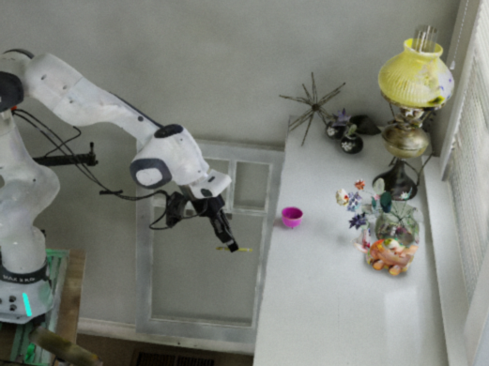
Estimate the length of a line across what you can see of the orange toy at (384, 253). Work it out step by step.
Real span ≈ 11.0 cm
Edges: (369, 248), (411, 263)
Span in pixels = √((411 - 369)² + (263 - 248)²) = 45 px
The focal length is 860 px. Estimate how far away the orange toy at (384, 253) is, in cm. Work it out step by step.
Distance = focal length × real span / span in pixels = 860 × 11.0 / 45 = 210.2 cm
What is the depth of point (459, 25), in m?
2.498
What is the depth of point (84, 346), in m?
3.284
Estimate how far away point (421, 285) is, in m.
2.129
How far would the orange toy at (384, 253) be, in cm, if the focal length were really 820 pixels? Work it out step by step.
Distance = focal length × real span / span in pixels = 820 × 11.0 / 45 = 200.4 cm
